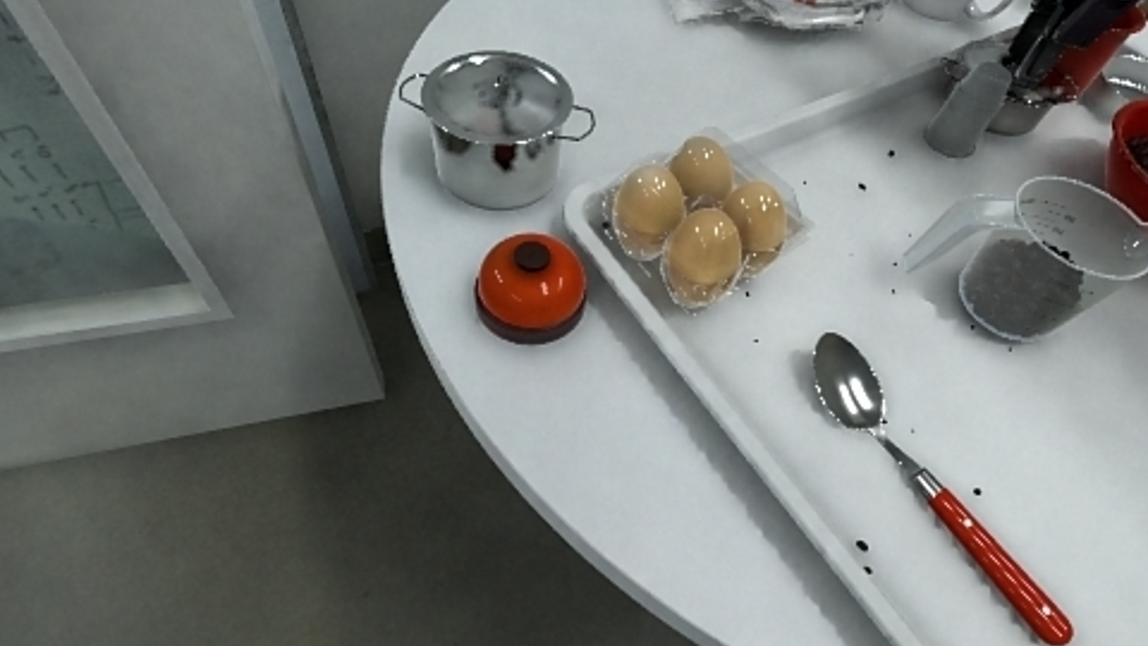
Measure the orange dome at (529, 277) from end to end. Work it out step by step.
Real size ~ 6.9 cm
Edges: (529, 232), (529, 344)
Size in pixels = 344 - 232 = 112 px
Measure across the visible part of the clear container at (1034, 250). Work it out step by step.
Real size ~ 10.8 cm
Edges: (984, 325), (1081, 182)
Size in pixels = sqrt((1081 - 984)**2 + (325 - 182)**2) = 173 px
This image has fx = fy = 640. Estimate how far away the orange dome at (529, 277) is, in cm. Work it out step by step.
Depth = focal length * real size / size in pixels = 640 * 6.9 / 112 = 39.4 cm
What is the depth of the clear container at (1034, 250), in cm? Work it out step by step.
Depth = focal length * real size / size in pixels = 640 * 10.8 / 173 = 40.0 cm
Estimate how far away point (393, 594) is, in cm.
95.3
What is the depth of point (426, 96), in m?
0.415
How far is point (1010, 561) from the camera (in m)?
0.333
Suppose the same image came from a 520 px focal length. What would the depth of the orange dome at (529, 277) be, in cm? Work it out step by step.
Depth = focal length * real size / size in pixels = 520 * 6.9 / 112 = 32.0 cm
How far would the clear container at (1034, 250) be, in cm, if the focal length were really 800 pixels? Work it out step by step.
Depth = focal length * real size / size in pixels = 800 * 10.8 / 173 = 49.9 cm
